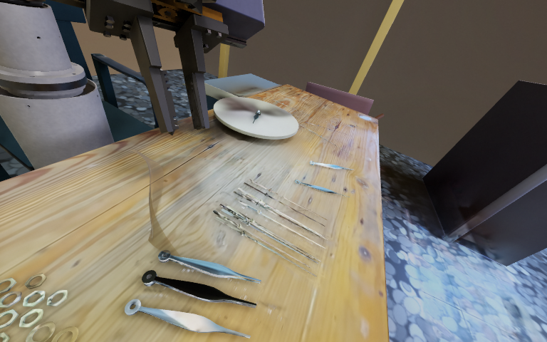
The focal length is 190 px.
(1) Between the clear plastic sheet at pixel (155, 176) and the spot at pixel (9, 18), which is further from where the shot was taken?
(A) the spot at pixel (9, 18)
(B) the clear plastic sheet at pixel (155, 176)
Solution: (A)
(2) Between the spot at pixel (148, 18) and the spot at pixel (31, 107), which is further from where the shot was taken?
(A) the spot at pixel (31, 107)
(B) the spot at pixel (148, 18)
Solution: (A)
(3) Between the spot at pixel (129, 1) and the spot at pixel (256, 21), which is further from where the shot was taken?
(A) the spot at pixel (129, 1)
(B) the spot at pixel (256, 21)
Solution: (B)
